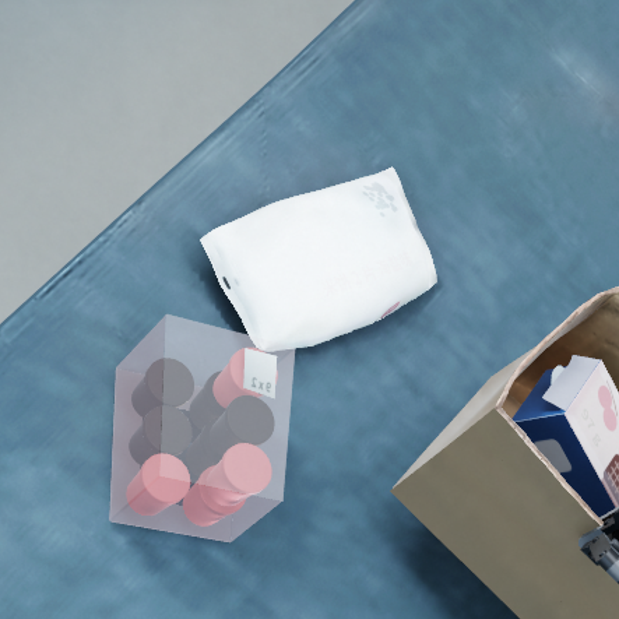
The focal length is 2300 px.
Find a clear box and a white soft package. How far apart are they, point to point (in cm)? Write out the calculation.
Clear box: pixel (245, 383), depth ~ 144.1 cm
White soft package: pixel (305, 282), depth ~ 153.6 cm
Gap across the image ~ 8.3 cm
Depth gap = 153.6 - 144.1 = 9.5 cm
Distance = sqrt(gap across the image**2 + depth gap**2) = sqrt(8.3**2 + 9.5**2) = 12.6 cm
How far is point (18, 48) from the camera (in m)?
2.433
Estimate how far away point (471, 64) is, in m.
1.707
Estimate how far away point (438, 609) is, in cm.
154.4
